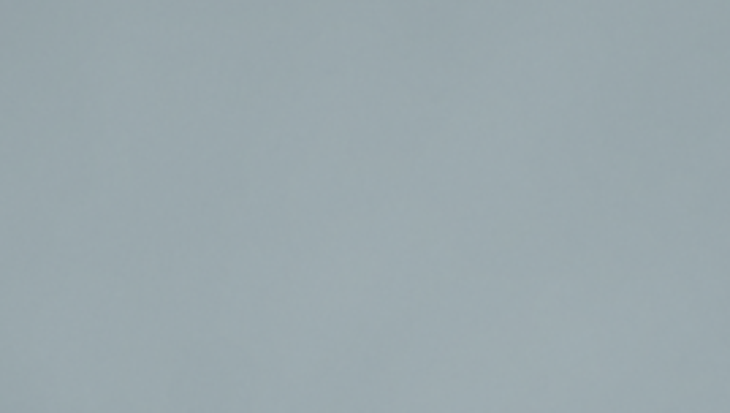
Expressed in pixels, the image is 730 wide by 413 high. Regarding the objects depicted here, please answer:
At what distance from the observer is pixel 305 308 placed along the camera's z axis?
1.610 ft

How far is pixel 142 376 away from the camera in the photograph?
465 mm

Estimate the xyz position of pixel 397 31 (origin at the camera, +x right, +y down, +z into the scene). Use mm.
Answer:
(14, -74, 599)

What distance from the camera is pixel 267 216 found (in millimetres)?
520

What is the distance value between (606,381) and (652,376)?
0.054ft

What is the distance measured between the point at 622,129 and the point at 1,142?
0.246 metres

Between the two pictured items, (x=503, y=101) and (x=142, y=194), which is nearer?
(x=142, y=194)

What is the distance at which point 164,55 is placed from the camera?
22.79 inches

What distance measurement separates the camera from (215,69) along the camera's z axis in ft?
1.886

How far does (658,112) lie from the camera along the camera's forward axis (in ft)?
1.883

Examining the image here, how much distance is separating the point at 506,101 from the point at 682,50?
85mm

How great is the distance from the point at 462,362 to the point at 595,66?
170mm

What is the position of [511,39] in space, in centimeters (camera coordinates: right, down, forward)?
(6.2, -7.0, 60.0)

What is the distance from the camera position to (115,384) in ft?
1.516

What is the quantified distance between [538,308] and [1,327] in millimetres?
190

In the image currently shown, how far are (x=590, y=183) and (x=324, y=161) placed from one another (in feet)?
0.337

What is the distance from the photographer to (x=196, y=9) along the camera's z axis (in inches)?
23.65

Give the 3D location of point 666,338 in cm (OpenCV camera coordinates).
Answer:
(10.5, 4.6, 49.3)

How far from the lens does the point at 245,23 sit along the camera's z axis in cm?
59.6
